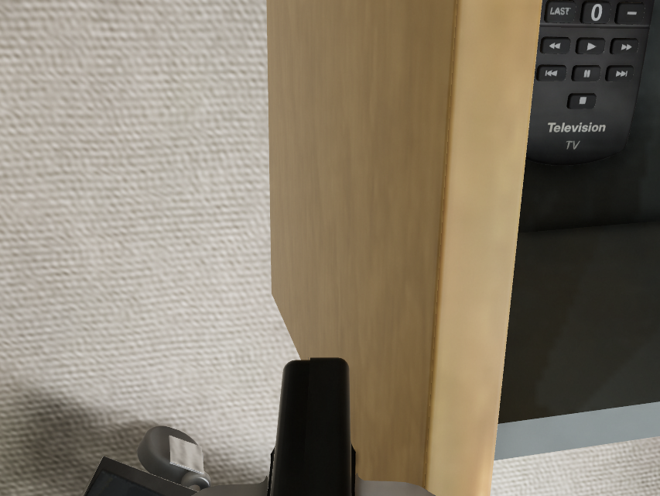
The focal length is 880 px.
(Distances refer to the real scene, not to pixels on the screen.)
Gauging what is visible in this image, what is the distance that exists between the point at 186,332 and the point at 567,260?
1.420ft

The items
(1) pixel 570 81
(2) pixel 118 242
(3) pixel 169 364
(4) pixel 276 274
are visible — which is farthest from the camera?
(3) pixel 169 364

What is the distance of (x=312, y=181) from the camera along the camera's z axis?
0.941ft

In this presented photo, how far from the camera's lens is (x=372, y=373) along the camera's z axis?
233 mm

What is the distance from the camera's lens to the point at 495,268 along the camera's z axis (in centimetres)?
17.9

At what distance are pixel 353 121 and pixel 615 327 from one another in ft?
0.399

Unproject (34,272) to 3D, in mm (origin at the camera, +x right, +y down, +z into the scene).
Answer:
(-223, 18, 666)

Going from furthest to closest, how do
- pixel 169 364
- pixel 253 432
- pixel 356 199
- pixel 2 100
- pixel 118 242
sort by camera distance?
pixel 253 432
pixel 169 364
pixel 118 242
pixel 2 100
pixel 356 199

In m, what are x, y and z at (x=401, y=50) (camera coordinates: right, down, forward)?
(0.015, -0.042, 0.187)

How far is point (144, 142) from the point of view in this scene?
0.648 metres

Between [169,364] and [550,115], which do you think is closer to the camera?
[550,115]

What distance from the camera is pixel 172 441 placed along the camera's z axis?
724mm

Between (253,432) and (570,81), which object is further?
(253,432)

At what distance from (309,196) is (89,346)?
0.456 metres

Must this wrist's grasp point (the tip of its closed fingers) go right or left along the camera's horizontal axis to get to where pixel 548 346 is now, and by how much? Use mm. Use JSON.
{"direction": "right", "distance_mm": 71}

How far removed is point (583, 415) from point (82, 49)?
48.0 centimetres

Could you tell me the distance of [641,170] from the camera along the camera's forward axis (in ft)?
1.237

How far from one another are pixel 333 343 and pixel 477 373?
0.306ft

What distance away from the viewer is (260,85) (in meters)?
0.653

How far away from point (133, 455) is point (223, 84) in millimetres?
327

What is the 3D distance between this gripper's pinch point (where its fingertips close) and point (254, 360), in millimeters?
603

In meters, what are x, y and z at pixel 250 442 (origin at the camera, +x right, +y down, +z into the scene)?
(-0.070, 0.172, 0.776)

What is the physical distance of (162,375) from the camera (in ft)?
2.387

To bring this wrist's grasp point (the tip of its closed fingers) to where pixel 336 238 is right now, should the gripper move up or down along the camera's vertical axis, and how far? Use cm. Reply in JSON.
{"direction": "up", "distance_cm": 3.0}

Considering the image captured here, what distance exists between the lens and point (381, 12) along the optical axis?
0.651ft

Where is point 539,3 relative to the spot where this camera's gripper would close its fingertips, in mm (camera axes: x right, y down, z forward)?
(40, -71, 10)

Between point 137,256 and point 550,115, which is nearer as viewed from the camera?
point 550,115
